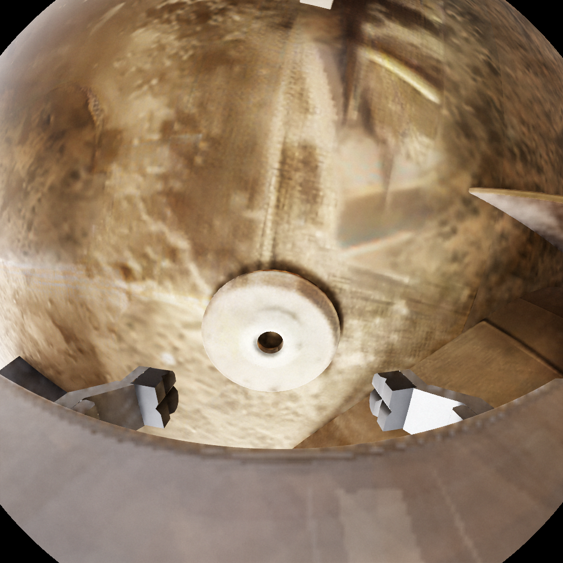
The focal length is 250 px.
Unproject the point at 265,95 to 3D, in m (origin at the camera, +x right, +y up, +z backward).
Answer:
(-0.007, 0.084, -0.090)

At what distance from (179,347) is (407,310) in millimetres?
127

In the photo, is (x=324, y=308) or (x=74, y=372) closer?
(x=324, y=308)

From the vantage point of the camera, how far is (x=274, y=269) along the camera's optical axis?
0.114 meters

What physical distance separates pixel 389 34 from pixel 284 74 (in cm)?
7.0

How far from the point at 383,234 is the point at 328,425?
12.4 centimetres

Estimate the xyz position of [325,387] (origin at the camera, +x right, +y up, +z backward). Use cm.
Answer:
(2.6, -6.2, -13.5)

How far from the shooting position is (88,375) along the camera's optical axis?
0.452 ft

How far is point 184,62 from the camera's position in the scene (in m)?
0.082

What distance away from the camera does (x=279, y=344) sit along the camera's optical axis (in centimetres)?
12.6

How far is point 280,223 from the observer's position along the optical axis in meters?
0.108

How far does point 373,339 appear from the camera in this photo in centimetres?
12.6

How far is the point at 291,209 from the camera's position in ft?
0.349

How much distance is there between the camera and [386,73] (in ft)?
0.281

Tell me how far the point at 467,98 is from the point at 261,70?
0.119 meters

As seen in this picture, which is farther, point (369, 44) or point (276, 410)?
point (276, 410)
